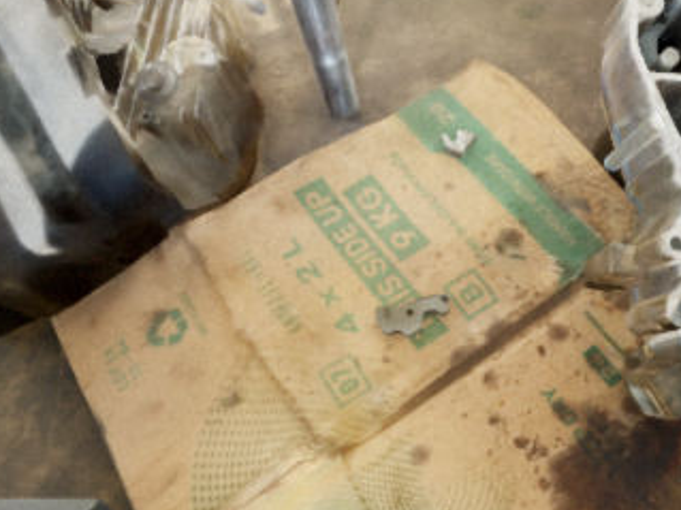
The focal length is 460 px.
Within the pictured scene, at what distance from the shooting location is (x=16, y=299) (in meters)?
0.470

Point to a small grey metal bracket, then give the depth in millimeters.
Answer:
(430,306), 381 millimeters

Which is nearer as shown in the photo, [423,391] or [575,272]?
[423,391]

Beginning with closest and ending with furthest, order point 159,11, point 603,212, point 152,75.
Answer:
point 603,212
point 152,75
point 159,11

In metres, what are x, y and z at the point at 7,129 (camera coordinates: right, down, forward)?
(-0.219, -0.080, 0.413)

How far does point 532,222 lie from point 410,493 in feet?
0.859

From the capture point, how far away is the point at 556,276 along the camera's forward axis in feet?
1.258

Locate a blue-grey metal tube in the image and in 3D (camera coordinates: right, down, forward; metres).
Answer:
[319,24], at (-0.006, -0.231, 0.546)

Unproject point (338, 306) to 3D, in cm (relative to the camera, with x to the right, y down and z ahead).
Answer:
(0.6, 4.7, 40.4)

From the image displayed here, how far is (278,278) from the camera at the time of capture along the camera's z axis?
1.413 ft

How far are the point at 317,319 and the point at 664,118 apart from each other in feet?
0.959

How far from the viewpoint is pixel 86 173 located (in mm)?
423

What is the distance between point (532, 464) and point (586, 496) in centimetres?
4.5

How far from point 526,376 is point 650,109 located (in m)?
0.210

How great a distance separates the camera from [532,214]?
0.417m

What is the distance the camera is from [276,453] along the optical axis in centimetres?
34.8

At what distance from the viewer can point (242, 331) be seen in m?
0.410

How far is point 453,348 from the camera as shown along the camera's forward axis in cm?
36.7

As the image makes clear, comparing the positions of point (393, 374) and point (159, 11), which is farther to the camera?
point (159, 11)
